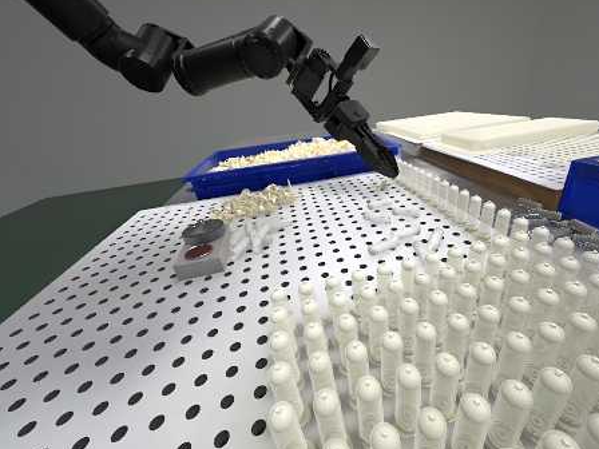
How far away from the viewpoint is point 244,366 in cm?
23.0

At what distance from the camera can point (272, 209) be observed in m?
0.512

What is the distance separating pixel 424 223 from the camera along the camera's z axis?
0.383 meters

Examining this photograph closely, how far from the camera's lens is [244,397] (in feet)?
0.677

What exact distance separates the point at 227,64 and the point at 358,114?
262mm

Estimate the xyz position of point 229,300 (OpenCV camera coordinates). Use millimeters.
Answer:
(-73, 86, 314)

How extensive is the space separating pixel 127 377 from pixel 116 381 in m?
0.016

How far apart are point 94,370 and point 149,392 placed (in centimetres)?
7.0

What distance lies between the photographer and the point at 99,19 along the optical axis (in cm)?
51.4

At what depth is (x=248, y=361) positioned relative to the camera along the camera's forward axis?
23.4 centimetres

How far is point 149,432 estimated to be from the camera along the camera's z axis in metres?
0.203

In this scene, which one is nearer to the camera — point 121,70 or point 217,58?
point 217,58

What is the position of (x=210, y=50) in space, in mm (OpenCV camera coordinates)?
(-154, -326, 520)

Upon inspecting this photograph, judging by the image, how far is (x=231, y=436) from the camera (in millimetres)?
185

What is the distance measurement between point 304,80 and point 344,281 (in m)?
0.408

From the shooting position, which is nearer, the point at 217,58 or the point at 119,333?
the point at 119,333

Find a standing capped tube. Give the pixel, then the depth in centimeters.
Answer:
(471, 227), 32.6 centimeters

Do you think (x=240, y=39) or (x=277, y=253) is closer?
(x=277, y=253)
